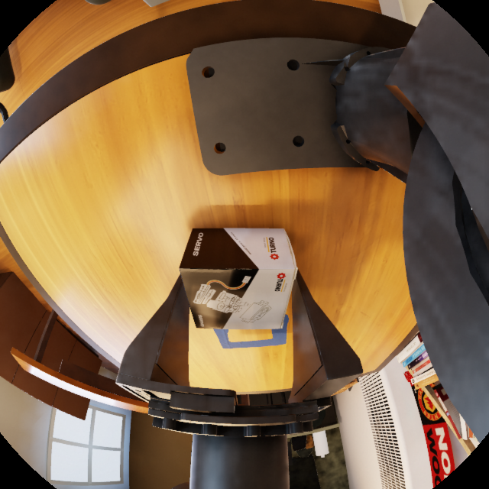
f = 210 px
Question: Relative to the hand, does the spot at pixel 109,257 fall on the left or right?
Answer: Left

Question: How distant is the spot at pixel 402,315 from the gripper fingertips?
Answer: 0.229 meters

Question: Can you tell me the distance from the gripper's fingers to the spot at pixel 119,60?
Answer: 0.156 meters

Question: how far forward must the claw go to be level with the spot at pixel 109,257
Answer: 0.009 meters

